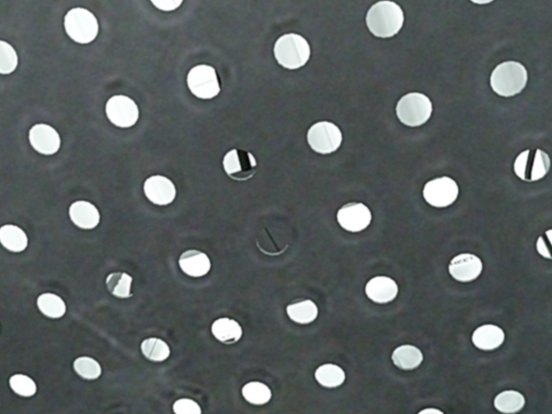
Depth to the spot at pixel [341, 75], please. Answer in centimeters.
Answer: 13.1 cm
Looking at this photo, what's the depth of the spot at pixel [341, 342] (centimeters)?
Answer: 15.4 cm
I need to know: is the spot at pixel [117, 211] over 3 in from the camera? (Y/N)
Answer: Y
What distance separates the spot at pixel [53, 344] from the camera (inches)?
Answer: 6.4 in
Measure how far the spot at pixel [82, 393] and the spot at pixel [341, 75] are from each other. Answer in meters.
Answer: 0.088 m
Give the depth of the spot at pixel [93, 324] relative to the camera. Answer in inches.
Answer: 6.2 in
